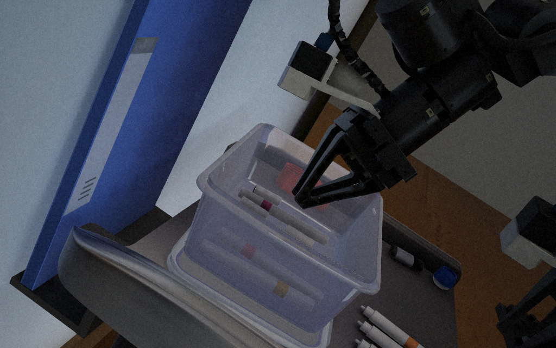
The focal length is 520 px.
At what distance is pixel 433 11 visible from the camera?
41.0 cm

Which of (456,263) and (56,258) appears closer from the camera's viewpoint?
(56,258)

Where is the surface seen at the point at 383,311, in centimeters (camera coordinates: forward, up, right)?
(61.2, -16.3, 12.4)

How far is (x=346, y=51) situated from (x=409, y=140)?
9.5 cm

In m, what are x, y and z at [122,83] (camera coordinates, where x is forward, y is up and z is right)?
(0.420, 0.073, -0.126)

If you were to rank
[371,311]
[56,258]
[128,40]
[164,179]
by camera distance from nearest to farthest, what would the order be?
[128,40]
[56,258]
[371,311]
[164,179]

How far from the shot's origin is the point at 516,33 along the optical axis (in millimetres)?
428

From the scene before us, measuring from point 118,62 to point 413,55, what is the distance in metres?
0.242

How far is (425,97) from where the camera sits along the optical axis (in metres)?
0.458

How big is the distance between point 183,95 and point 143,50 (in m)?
0.149

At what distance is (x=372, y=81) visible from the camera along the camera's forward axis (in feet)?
1.510

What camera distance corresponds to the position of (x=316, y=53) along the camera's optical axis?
444mm

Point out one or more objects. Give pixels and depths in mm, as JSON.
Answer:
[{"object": "white marker", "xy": [385, 341], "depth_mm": 541}, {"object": "blue cap", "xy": [446, 275], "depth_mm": 743}]

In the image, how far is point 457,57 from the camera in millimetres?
449

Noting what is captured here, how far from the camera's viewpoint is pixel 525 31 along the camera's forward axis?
0.423 metres

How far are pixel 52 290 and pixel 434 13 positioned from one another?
428 millimetres

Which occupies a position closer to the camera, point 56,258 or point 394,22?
point 394,22

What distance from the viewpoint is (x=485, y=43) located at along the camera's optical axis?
450 mm
